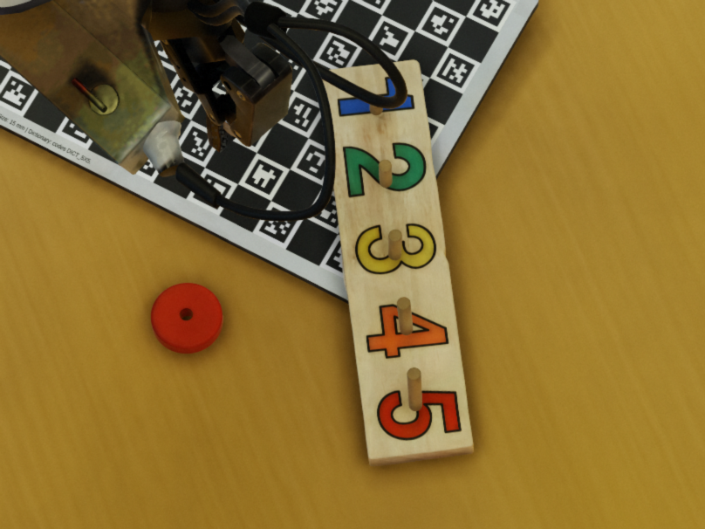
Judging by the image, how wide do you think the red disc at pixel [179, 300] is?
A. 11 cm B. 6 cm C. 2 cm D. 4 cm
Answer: D
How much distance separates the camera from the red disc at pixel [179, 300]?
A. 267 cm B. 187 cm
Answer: B
